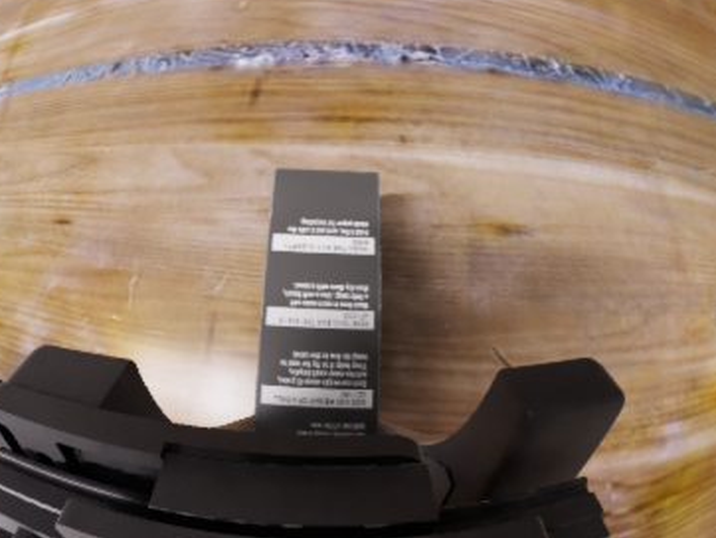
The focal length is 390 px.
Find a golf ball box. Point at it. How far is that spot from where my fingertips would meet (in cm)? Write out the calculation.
Where the fingertips would meet: pixel (312, 425), depth ≈ 14.6 cm
Golf ball box: pixel (311, 289), depth ≈ 13.8 cm
Forward = object depth - fingertip depth = 13.8 - 14.6 = -0.8 cm
Right of the fingertips ≈ 0.0 cm
Down from the fingertips ≈ -6.0 cm
Distance = √(forward² + right² + down²) = √((-0.8)² + 0.0² + (-6.0)²) = 6.1 cm
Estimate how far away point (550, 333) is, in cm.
17.7
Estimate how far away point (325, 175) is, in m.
0.156
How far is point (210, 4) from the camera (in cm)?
28.5
